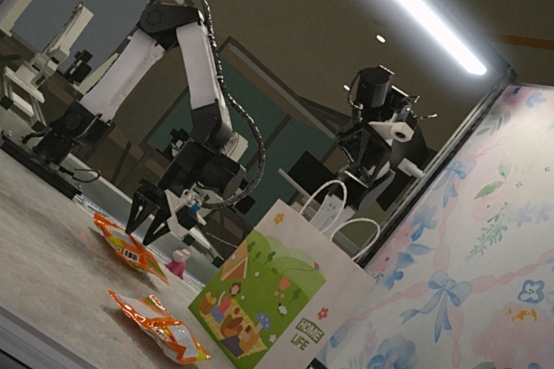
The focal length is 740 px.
Question: From where this photo was taken, how far away is the paper bag located at x=303, y=283? Use centimeters. Round it. Just the number.
Answer: 127

Question: Planning a pinch grasp on the paper bag located at x=303, y=283: how wide is it? Use centimeters. Round it. Just the number.
Answer: 23

